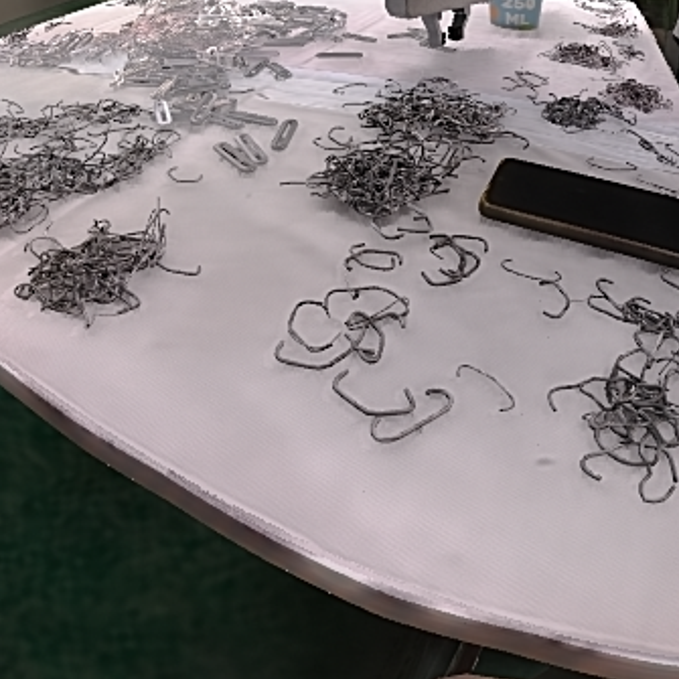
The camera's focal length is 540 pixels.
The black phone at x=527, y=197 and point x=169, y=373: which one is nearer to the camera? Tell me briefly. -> It's point x=169, y=373.
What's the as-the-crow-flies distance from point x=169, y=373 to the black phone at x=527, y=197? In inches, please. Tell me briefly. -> ~9.8 inches
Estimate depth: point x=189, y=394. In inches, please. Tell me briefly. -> Close to 9.6 inches.
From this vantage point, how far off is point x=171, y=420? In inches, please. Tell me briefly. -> 9.2 inches from the camera.
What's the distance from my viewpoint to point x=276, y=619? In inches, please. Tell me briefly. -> Looks like 34.8 inches.
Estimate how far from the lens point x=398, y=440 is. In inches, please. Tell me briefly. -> Its depth is about 9.1 inches.
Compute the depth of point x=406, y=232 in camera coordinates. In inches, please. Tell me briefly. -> The camera is 13.2 inches from point x=406, y=232.
